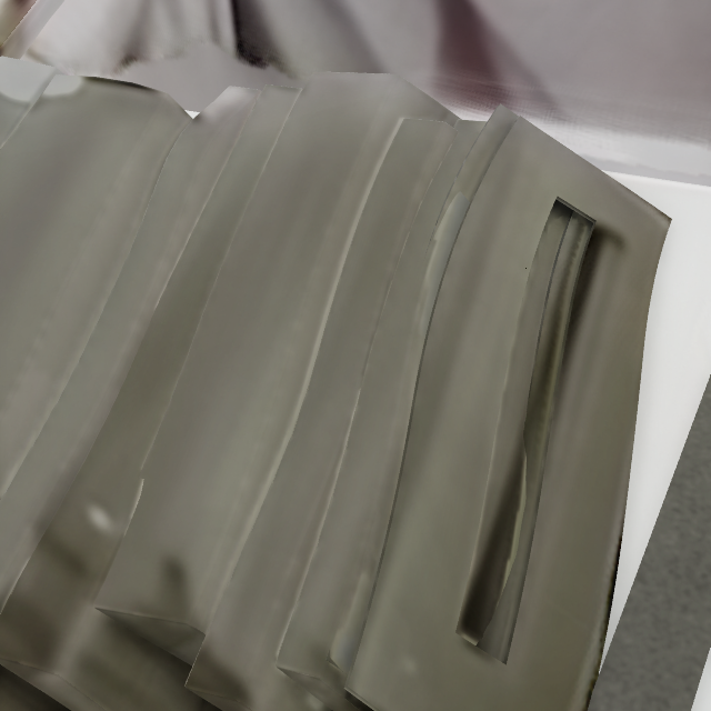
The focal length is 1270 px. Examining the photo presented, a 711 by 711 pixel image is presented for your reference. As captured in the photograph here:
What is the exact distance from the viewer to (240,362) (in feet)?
1.003

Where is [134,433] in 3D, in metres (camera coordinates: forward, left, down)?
(0.290, 0.050, 0.018)

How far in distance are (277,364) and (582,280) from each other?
4.10 inches

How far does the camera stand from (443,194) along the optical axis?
0.363m

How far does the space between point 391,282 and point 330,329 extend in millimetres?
24

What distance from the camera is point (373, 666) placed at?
252 millimetres

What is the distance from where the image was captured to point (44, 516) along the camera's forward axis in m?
0.270

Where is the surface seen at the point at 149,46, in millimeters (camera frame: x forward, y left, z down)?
(685, 111, -166)

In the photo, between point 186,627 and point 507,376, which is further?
point 507,376

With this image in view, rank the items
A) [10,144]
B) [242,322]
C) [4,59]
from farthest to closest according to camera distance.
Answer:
[4,59] → [10,144] → [242,322]

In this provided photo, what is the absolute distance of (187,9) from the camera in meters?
0.730

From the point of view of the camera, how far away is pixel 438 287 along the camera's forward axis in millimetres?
334

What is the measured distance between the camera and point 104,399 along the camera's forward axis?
298 millimetres

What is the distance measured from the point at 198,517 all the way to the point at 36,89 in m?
0.181

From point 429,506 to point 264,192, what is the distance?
0.387 ft

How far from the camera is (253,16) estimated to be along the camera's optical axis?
0.774m

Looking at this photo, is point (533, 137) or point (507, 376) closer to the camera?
point (507, 376)

